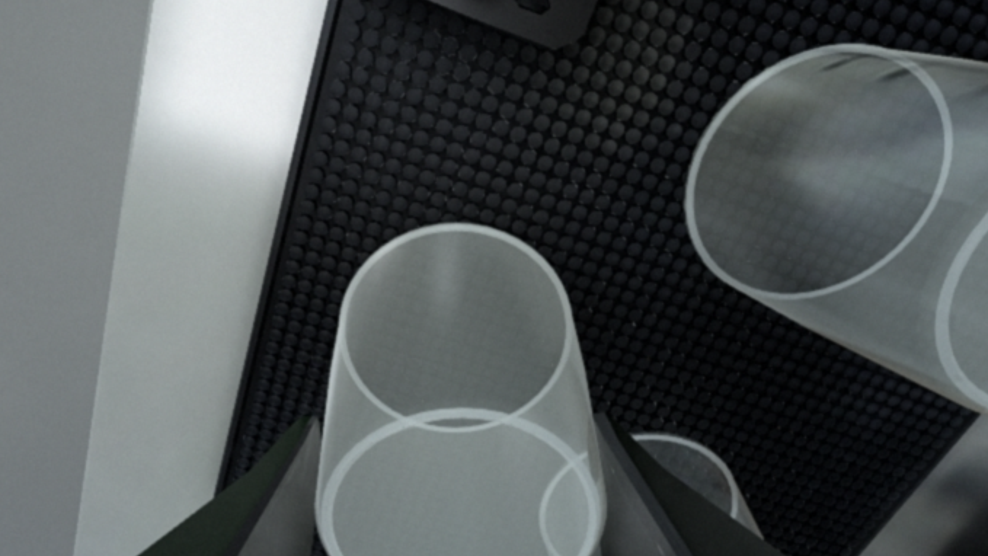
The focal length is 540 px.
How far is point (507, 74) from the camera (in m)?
0.18
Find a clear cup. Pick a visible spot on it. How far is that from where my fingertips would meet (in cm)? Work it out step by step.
Where the fingertips would meet: at (457, 458), depth ≈ 14.8 cm
Clear cup: at (482, 345), depth ≈ 12.8 cm
Forward = object depth - fingertip depth = 12.8 - 14.8 = -2.0 cm
Right of the fingertips ≈ 0.6 cm
Down from the fingertips ≈ -3.4 cm
Total distance = √(forward² + right² + down²) = √((-2.0)² + 0.6² + (-3.4)²) = 4.0 cm
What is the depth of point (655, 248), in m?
0.20
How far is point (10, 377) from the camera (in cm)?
117.3
